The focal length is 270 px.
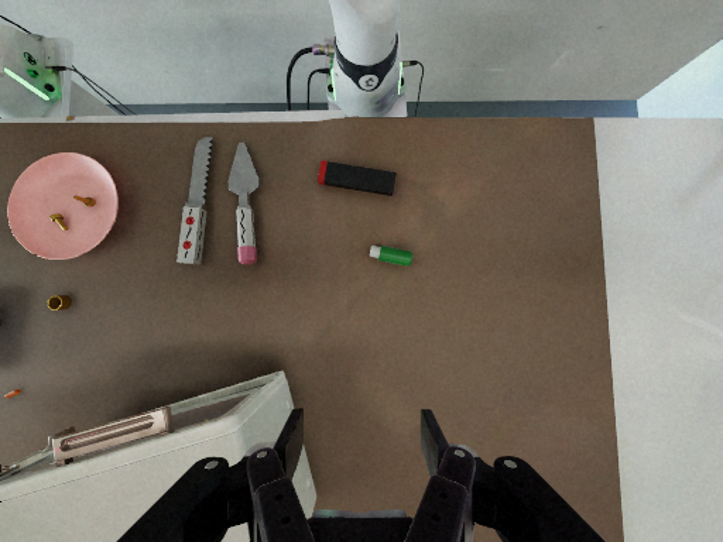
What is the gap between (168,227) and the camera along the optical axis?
504 millimetres

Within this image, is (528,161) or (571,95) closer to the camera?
(528,161)

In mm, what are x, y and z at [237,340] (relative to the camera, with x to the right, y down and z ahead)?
(-224, 127, 486)

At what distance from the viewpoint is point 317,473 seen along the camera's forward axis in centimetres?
46.1

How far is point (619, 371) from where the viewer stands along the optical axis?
0.475 m

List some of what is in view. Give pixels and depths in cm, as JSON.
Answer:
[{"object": "serrated blade", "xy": [198, 165], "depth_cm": 50.1}, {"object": "pink plate", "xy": [60, 182], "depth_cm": 50.7}, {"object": "pointed blade", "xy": [240, 170], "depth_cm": 49.9}, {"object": "tool handle", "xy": [243, 222], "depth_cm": 47.5}]

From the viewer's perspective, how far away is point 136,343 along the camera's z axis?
487mm

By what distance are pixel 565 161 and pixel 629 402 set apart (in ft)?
1.467

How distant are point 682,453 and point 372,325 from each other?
0.585m

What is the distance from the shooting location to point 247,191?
49.4cm

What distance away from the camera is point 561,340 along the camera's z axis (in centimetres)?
47.7

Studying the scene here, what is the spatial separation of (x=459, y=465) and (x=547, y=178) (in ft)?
1.827

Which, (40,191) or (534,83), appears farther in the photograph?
(534,83)

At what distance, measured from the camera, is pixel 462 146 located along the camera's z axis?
0.500 metres

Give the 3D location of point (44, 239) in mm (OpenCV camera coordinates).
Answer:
(-585, -59, 494)

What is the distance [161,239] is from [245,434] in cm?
40.5

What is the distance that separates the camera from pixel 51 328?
49.1 centimetres

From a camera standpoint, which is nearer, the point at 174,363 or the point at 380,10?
the point at 380,10
